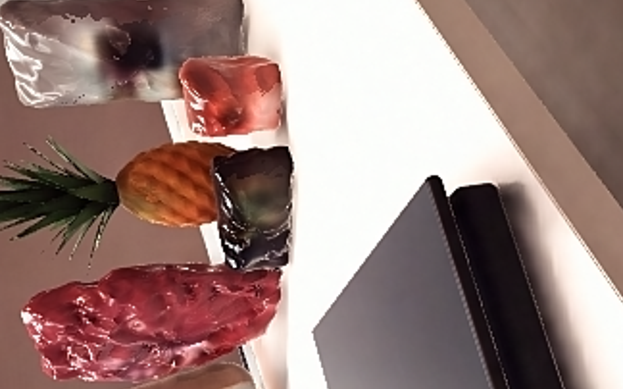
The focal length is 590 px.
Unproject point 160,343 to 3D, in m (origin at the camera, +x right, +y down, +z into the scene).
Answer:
(-0.136, 0.144, 0.595)

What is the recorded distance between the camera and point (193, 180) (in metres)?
0.557

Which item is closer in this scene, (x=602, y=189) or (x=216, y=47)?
(x=602, y=189)

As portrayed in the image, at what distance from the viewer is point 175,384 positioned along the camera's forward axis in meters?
0.651

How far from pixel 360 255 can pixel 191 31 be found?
260mm

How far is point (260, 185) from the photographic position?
0.474 m

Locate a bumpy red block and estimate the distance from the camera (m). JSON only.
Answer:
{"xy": [75, 332], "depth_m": 0.552}

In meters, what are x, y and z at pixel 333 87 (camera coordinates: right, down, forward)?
(0.016, -0.059, 0.364)

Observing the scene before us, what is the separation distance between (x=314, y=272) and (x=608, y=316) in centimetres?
33.6

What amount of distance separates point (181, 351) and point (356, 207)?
325 millimetres

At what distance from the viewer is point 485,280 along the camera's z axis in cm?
18.9

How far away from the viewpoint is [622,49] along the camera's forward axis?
1067 millimetres

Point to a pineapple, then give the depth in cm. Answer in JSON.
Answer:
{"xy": [172, 174], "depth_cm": 55.4}

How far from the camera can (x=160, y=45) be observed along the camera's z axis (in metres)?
0.533

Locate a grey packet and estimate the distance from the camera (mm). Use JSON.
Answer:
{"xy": [89, 58], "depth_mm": 527}

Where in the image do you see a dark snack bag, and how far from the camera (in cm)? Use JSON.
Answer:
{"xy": [252, 216], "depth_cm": 48.5}

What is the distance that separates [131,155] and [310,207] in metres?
0.794

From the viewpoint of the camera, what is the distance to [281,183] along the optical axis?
1.568 ft

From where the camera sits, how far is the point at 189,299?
0.567m

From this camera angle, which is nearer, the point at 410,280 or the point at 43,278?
the point at 410,280
